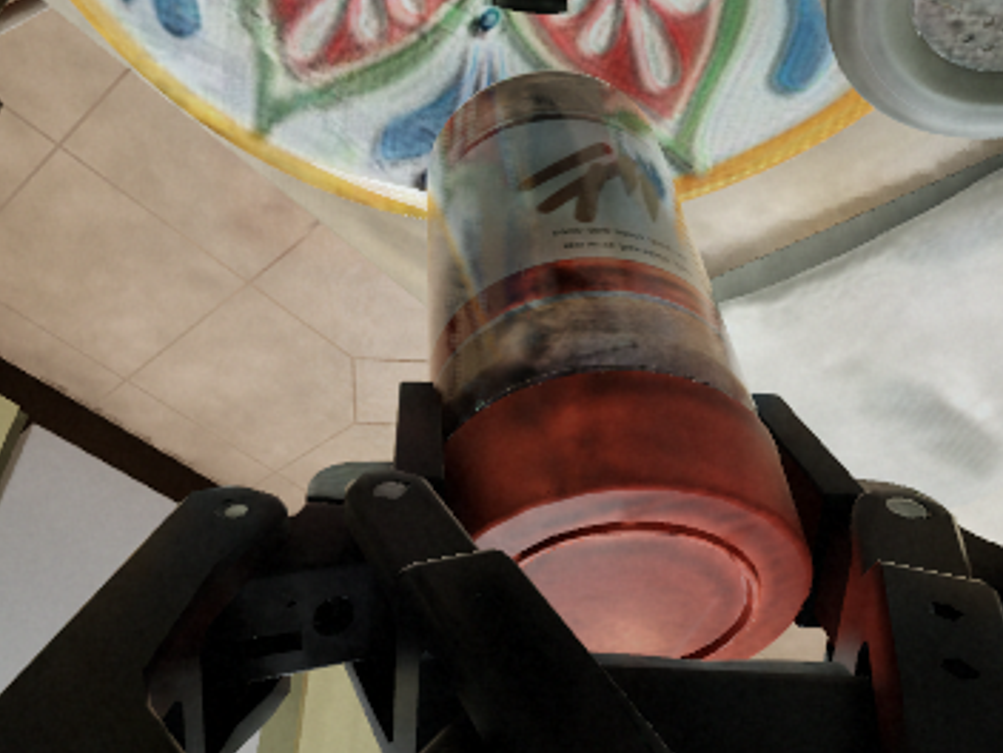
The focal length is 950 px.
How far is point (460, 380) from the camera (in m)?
0.15
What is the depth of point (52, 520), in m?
1.62
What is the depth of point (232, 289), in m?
1.60
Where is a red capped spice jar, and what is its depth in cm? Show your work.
Position in the image: (574, 195)
Opposite edges: (428, 261), (694, 239)
Size in the image = √((694 − 428)² + (261 − 239)²) = 267 px
True size ≈ 4.9 cm
Distance = focal length × true size ÷ size in the image = 950 × 4.9 ÷ 267 = 17.4 cm
